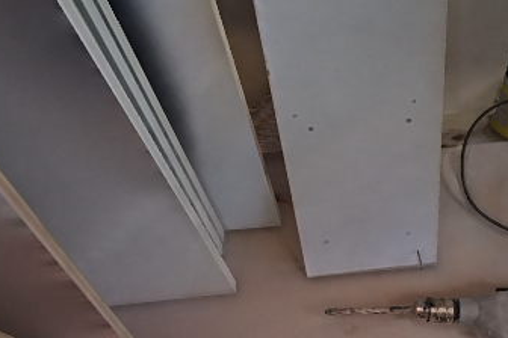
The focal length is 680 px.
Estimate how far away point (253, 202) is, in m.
1.099
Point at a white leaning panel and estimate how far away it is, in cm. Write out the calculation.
Pixel: (374, 135)
Opposite edges: (273, 102), (442, 102)
Apparent span = 442 − 273 = 169 px
Real span ≈ 21.6 cm
Depth = focal length × real span ÷ apparent span = 680 × 21.6 ÷ 169 = 86.9 cm
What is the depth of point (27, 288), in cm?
74.0
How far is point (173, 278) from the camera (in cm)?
106.1
